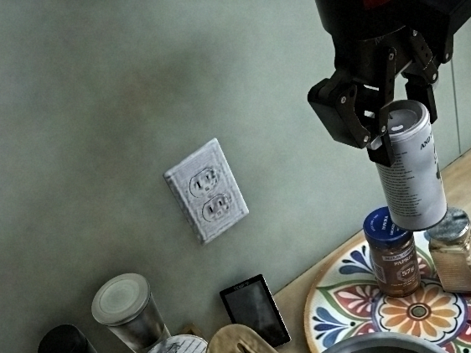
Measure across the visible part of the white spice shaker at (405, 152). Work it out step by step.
Physical size ≈ 12.0 cm
Edges: (395, 100), (420, 231)
Apparent size = √((420 - 395)² + (231 - 100)²) = 133 px
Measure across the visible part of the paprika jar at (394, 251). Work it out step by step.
Physical size ≈ 4.9 cm
Edges: (371, 258), (415, 246)
Apparent size = √((415 - 371)² + (258 - 246)²) = 46 px
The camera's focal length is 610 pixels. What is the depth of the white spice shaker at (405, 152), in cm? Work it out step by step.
Distance from the camera = focal length × physical size / apparent size = 610 × 12.0 / 133 = 55.0 cm
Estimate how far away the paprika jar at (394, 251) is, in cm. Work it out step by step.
Distance from the camera = focal length × physical size / apparent size = 610 × 4.9 / 46 = 65.0 cm
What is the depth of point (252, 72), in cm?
62.9
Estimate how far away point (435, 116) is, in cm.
50.3
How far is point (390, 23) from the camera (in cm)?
39.3
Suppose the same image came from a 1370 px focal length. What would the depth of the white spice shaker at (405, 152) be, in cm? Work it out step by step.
Distance from the camera = focal length × physical size / apparent size = 1370 × 12.0 / 133 = 123.6 cm
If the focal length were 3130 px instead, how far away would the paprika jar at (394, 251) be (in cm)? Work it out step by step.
Distance from the camera = focal length × physical size / apparent size = 3130 × 4.9 / 46 = 333.4 cm
